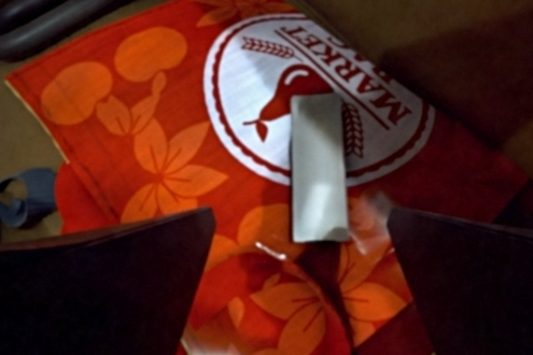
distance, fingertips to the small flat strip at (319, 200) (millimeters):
41
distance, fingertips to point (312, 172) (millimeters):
49
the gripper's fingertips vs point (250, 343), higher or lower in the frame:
higher
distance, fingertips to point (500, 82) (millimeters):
134
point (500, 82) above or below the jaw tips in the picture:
above
